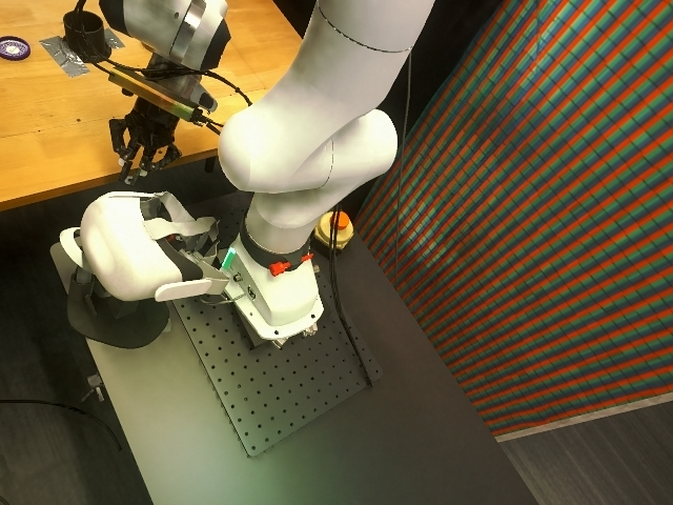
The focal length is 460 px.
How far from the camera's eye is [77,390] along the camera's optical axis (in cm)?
145.1

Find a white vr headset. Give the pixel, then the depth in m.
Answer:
[140, 253], 0.632 m

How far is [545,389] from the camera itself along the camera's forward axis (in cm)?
140.7

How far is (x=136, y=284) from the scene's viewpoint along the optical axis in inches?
24.77

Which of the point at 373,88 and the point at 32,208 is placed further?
the point at 32,208

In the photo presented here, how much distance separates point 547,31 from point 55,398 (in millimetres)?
1713

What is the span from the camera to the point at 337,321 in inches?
36.72

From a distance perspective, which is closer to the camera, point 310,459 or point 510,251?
point 310,459

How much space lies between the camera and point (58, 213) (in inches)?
67.56

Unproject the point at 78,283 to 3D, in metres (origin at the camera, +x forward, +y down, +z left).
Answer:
(0.752, 0.052, 0.430)

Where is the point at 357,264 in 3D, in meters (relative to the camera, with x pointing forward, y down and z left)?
(1.037, 0.027, -0.046)

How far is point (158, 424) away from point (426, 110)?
3.713 feet

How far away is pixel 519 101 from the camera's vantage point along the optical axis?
3.829ft

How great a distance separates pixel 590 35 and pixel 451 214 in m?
0.61

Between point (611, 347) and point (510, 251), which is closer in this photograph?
point (611, 347)

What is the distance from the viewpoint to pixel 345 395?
0.86m

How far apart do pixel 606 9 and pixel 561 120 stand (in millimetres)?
236

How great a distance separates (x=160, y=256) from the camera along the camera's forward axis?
0.66 meters
